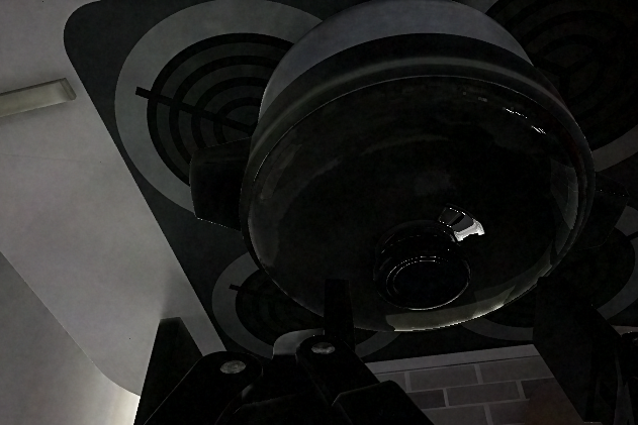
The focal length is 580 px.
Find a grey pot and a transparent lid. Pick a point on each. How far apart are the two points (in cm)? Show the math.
Grey pot: pixel (304, 83), depth ≈ 18.5 cm
Transparent lid: pixel (442, 185), depth ≈ 17.9 cm
Difference in the image plane ≈ 5.3 cm
Depth difference = 18.5 - 17.9 = 0.6 cm
Straight-line distance = √(difference in the image plane² + depth difference²) = √(5.3² + 0.6²) = 5.3 cm
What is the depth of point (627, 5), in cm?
21.7
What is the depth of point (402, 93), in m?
0.17
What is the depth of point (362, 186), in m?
0.18
